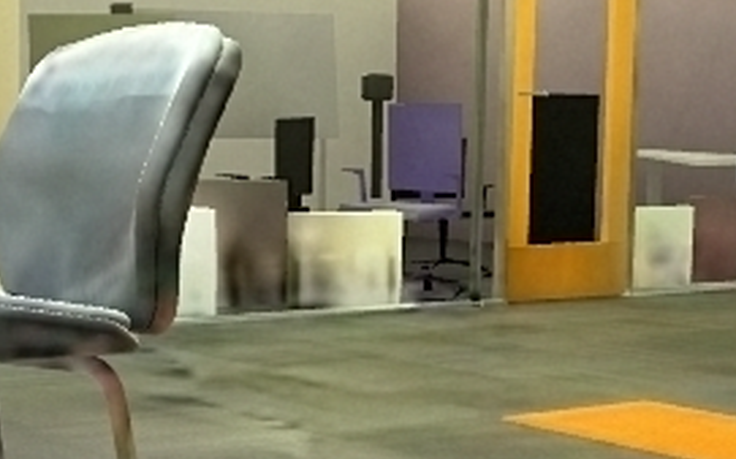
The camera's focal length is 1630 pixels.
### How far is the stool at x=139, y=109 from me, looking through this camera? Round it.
1.7 metres.

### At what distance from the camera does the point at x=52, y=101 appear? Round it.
1.9 metres.

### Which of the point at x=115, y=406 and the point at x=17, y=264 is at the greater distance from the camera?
The point at x=17, y=264.

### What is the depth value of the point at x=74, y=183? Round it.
1.8 metres.

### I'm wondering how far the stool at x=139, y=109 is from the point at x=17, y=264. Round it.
0.3 metres.

